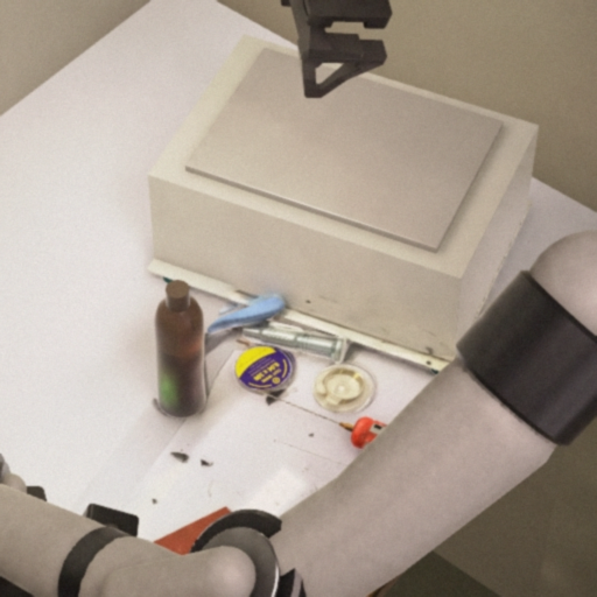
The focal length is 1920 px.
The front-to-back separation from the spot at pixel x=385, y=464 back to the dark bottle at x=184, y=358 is 0.54 m.
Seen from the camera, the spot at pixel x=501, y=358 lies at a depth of 1.06 m.
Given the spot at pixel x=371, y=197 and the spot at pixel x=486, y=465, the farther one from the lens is the spot at pixel x=371, y=197.
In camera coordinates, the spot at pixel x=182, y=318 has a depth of 1.60 m.
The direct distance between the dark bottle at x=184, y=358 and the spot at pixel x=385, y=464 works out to 0.56 m.
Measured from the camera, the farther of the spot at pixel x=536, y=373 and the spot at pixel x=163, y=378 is the spot at pixel x=163, y=378.
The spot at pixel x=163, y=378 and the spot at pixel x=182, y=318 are 0.08 m apart.
